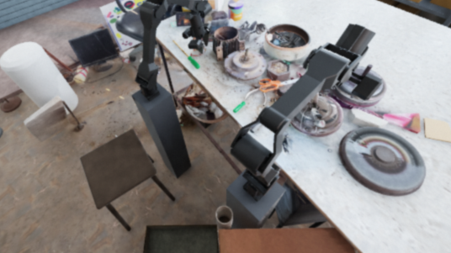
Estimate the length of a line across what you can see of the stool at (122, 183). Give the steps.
Real span ≈ 33.4 cm
Opposite edges: (94, 200), (153, 166)
Apparent span = √((153 − 94)² + (200 − 166)²) = 68 px
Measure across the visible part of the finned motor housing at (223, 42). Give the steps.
Real span ≈ 14.7 cm
Opposite edges: (212, 48), (239, 34)
Apparent span = √((239 − 212)² + (48 − 34)²) = 30 px
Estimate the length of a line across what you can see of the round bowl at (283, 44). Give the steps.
Real span ≈ 27.3 cm
Opposite edges: (255, 27), (306, 52)
Apparent span = √((306 − 255)² + (52 − 27)²) = 57 px
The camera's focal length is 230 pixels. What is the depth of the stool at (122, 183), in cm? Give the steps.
Distance from the camera = focal length × real span ÷ apparent span = 230 × 33.4 ÷ 68 = 113.0 cm
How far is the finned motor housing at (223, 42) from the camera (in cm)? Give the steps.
Distance from the camera = focal length × real span ÷ apparent span = 230 × 14.7 ÷ 30 = 112.7 cm
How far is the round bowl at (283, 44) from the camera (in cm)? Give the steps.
Distance from the camera = focal length × real span ÷ apparent span = 230 × 27.3 ÷ 57 = 110.2 cm
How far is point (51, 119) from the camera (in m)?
1.887
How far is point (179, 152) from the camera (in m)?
1.488
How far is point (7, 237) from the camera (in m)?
1.578
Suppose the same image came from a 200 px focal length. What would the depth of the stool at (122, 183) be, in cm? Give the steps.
Distance from the camera = focal length × real span ÷ apparent span = 200 × 33.4 ÷ 68 = 98.2 cm
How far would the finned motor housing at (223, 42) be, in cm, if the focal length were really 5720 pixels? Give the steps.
Distance from the camera = focal length × real span ÷ apparent span = 5720 × 14.7 ÷ 30 = 2802.8 cm
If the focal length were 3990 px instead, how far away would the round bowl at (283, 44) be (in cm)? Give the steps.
Distance from the camera = focal length × real span ÷ apparent span = 3990 × 27.3 ÷ 57 = 1911.0 cm
